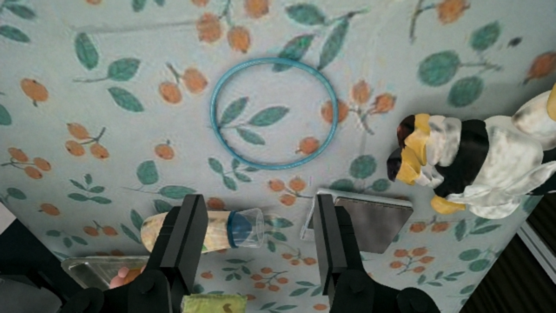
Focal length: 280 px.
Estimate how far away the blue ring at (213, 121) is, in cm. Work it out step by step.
Actual size ≈ 13.0 cm
Edge pixels: (209, 113), (338, 113)
Apparent size = 338 - 209 = 129 px
Depth = focal length · actual size / apparent size = 280 · 13.0 / 129 = 28.2 cm
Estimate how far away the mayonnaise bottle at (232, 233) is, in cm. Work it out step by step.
Actual size ≈ 4.6 cm
Edge pixels: (231, 211), (233, 248)
Apparent size = √((233 - 231)² + (248 - 211)²) = 37 px
Depth = focal length · actual size / apparent size = 280 · 4.6 / 37 = 34.8 cm
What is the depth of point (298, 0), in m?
0.226
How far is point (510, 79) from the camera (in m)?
0.261
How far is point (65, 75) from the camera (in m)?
0.272
